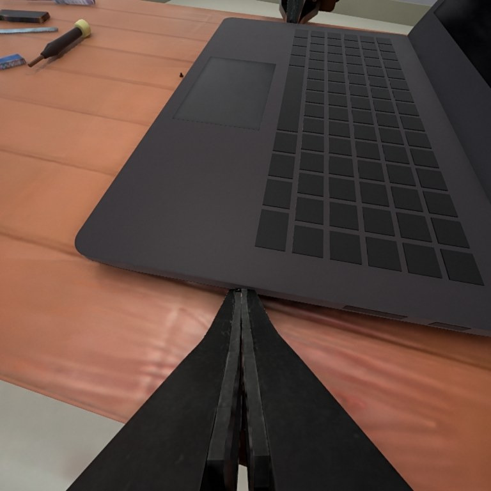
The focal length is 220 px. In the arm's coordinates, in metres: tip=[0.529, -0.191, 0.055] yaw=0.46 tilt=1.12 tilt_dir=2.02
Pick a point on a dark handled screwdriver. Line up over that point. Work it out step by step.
Dark handled screwdriver: at (48, 52)
Going straight down, the gripper lands at: (241, 304)
Gap right in the picture ≈ -0.192 m
Gap up in the picture ≈ 0.254 m
Picture right, in the arm's axes = (cos(yaw), sin(yaw)) = (cos(0.46), sin(0.46)) = (0.896, 0.444)
Picture up, in the arm's axes = (-sin(yaw), cos(yaw)) = (-0.444, 0.896)
Move = gap right × picture right + gap up × picture up = -0.192 × (0.896, 0.444) + 0.254 × (-0.444, 0.896) = (-0.285, 0.142) m
Target = tip + move = (0.529, -0.191) + (-0.285, 0.142) = (0.244, -0.049) m
Length of the move = √((-0.285)² + 0.142²) = 0.318 m
Lined up before moving (within 0.02 m)? 0.318 ≥ 0.02, so no
